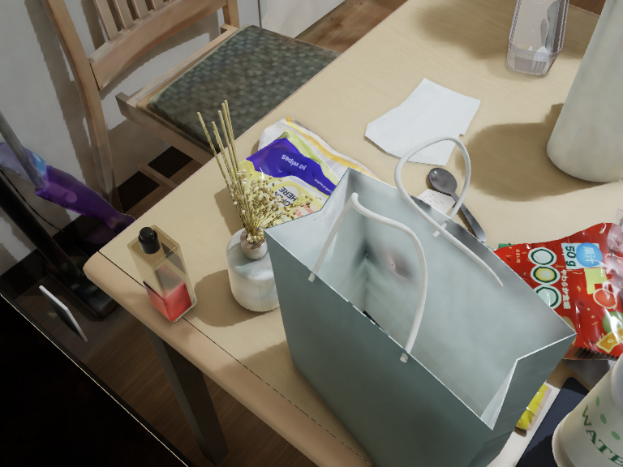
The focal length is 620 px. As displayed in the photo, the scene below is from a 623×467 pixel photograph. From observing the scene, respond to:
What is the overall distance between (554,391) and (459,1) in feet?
2.416

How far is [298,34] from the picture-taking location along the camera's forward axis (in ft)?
7.550

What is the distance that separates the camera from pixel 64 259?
1.518 metres

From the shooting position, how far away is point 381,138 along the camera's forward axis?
902 millimetres

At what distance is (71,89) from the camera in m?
1.439

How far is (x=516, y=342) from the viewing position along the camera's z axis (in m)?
0.484

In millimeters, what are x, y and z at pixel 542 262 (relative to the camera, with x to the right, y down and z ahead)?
(261, 33, 704)

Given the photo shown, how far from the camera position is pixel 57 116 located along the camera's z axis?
1.445m

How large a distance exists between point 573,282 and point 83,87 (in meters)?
1.114

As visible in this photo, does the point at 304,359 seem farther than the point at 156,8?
No

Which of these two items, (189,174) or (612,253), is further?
(189,174)

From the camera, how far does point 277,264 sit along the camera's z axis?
498mm

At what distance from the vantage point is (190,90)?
4.608ft

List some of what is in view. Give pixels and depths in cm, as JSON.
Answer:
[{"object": "green paper shopping bag", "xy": [466, 347], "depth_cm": 55.3}, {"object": "wooden chair", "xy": [139, 36], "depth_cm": 145.3}, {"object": "dried flowers", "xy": [248, 253], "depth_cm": 66.9}, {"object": "red perfume bottle", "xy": [163, 250], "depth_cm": 63.2}, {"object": "white napkin", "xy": [410, 117], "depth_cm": 92.9}]

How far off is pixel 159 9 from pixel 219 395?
0.923 meters

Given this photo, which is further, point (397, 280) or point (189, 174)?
point (189, 174)

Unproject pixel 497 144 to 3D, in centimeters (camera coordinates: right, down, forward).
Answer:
(26.8, -12.8, 89.6)

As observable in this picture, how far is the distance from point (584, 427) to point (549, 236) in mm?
309
